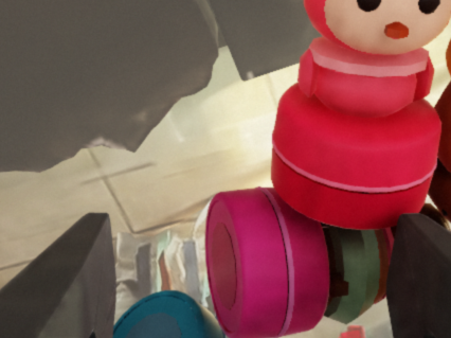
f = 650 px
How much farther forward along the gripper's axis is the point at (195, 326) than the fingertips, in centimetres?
roughly 0.9 cm
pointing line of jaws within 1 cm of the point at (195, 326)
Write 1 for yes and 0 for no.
0
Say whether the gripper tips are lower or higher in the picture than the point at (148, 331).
higher
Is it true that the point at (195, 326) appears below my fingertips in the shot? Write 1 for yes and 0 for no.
1
